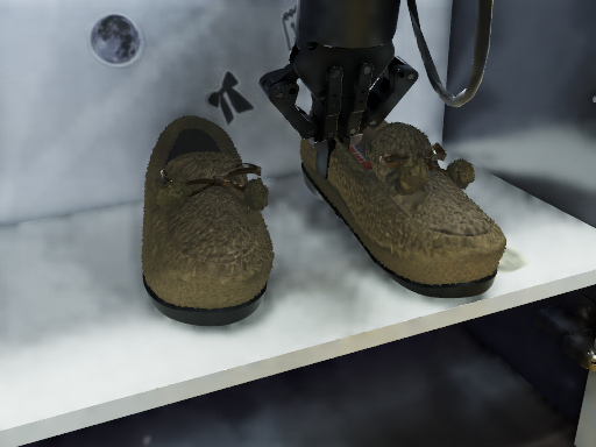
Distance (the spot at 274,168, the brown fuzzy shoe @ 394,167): 227 mm
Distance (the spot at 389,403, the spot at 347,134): 296 mm
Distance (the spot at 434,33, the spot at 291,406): 424 mm
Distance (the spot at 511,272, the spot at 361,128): 167 mm
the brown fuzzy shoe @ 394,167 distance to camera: 472 mm
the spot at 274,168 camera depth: 677 mm
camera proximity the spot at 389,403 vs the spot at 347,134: the spot at 347,134
